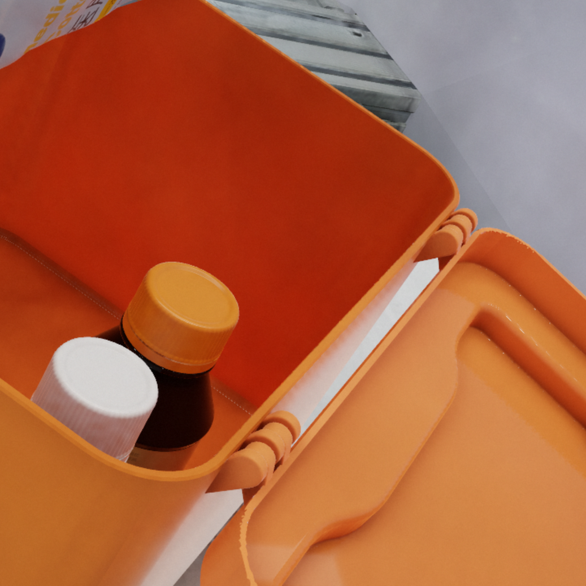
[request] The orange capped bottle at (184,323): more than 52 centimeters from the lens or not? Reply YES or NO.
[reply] NO
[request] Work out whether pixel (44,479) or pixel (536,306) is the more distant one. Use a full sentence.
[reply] Of pixel (44,479) and pixel (536,306), the one sitting further away is pixel (536,306).
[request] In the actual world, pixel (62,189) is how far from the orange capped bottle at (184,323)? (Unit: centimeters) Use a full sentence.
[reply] The actual distance between pixel (62,189) and the orange capped bottle at (184,323) is close to 16.2 centimeters.
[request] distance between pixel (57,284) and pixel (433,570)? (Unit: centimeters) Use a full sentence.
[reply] Measured point to point, pixel (57,284) and pixel (433,570) are 22.1 centimeters apart.
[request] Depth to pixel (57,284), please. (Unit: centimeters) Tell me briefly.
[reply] Pixel (57,284) has a depth from the camera of 52.7 centimeters.
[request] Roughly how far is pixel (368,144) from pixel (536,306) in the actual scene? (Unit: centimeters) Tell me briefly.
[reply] distance from pixel (368,144) to pixel (536,306) is roughly 7.7 centimeters
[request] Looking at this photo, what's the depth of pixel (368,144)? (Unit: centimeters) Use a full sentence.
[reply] Judging by eye, pixel (368,144) is 46.6 centimeters from the camera.
